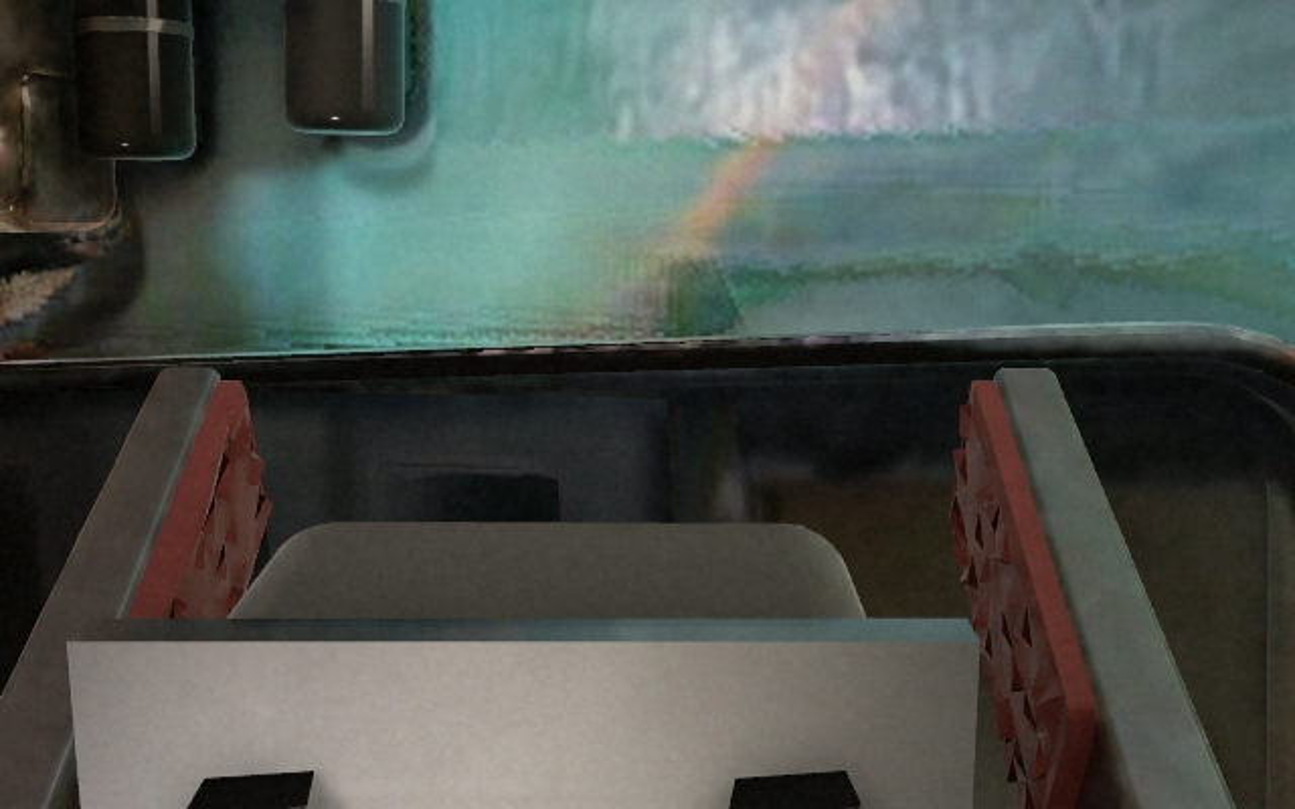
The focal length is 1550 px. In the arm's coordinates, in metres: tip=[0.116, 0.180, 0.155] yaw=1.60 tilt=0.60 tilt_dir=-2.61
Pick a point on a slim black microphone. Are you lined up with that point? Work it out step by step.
Slim black microphone: at (140, 85)
Spot straight below the gripper: (791, 371)
Error right in the image ≈ -0.126 m
Error up in the image ≈ 0.045 m
Image right, in the arm's axes = (cos(yaw), sin(yaw)) = (cos(1.60), sin(1.60)) = (-0.029, 1.000)
Image up, in the arm's axes = (-sin(yaw), cos(yaw)) = (-1.000, -0.029)
Move = error right × image right + error up × image up = -0.126 × (-0.029, 1.000) + 0.045 × (-1.000, -0.029) = (-0.041, -0.127) m
Target = tip + move = (0.116, 0.180) + (-0.041, -0.127) = (0.075, 0.053) m
Length of the move = √((-0.041)² + (-0.127)²) = 0.133 m
Lined up (within 0.02 m)? 0.133 ≥ 0.02, so no
